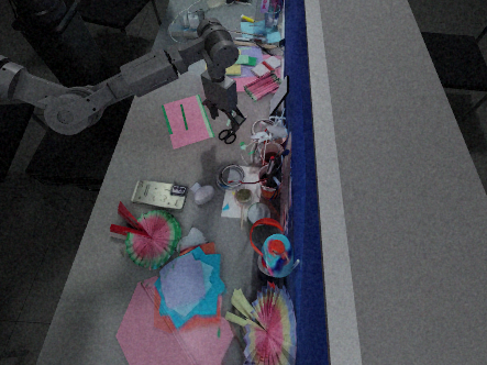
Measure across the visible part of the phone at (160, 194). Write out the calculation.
Actual span ~ 16.3 cm
Edges: (134, 190), (185, 198)
Span in the image = sqrt((185 - 134)**2 + (198 - 190)**2) = 52 px
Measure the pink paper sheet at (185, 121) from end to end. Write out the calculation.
Actual span ~ 14.8 cm
Edges: (167, 127), (207, 115)
Span in the image = sqrt((207 - 167)**2 + (127 - 115)**2) = 42 px
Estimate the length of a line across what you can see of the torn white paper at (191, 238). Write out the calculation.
Actual span ~ 7.5 cm
Edges: (177, 246), (202, 234)
Span in the image = sqrt((202 - 177)**2 + (246 - 234)**2) = 28 px
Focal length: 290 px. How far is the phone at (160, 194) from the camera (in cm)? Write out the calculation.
Depth = focal length * actual span / span in the image = 290 * 16.3 / 52 = 90.9 cm
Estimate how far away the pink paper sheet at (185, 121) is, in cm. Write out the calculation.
Depth = focal length * actual span / span in the image = 290 * 14.8 / 42 = 102.2 cm
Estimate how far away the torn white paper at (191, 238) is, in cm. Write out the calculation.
Depth = focal length * actual span / span in the image = 290 * 7.5 / 28 = 77.7 cm
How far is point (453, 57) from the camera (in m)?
1.64
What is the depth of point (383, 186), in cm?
91.2
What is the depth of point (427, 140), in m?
1.01
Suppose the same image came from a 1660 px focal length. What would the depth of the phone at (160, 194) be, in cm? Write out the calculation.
Depth = focal length * actual span / span in the image = 1660 * 16.3 / 52 = 520.3 cm
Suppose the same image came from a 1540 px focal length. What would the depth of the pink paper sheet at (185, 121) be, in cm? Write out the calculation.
Depth = focal length * actual span / span in the image = 1540 * 14.8 / 42 = 542.7 cm
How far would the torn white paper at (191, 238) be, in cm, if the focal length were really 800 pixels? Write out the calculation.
Depth = focal length * actual span / span in the image = 800 * 7.5 / 28 = 214.3 cm
